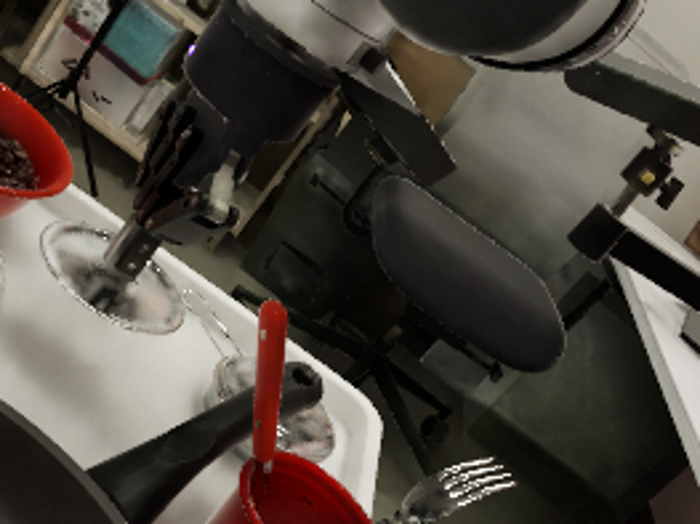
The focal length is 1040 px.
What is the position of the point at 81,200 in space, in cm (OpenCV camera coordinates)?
(-20.0, -4.5, 75.8)

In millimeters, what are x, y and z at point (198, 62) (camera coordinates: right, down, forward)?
(-80, -104, 541)

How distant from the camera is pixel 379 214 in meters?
2.151

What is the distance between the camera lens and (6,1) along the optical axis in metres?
2.252

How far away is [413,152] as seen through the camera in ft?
1.821

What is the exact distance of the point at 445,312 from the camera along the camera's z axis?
2.103 m

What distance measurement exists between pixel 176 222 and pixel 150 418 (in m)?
0.155

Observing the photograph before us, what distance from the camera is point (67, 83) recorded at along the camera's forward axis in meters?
2.416

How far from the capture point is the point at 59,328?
65.2 cm

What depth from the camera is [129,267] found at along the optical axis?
59.7 centimetres

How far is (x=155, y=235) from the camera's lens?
57.0 centimetres

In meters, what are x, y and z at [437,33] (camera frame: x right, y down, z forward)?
(0.033, -0.089, 0.413)

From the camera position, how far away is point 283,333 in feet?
1.625
